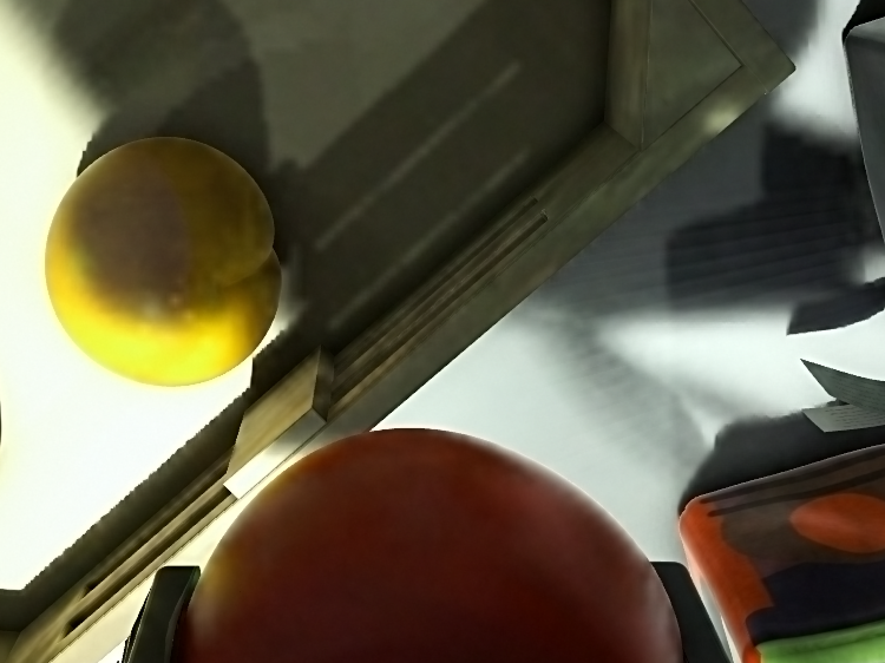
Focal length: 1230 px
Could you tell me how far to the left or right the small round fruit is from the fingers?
65 mm left, more or less.

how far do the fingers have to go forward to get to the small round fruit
I'd say 89 mm.

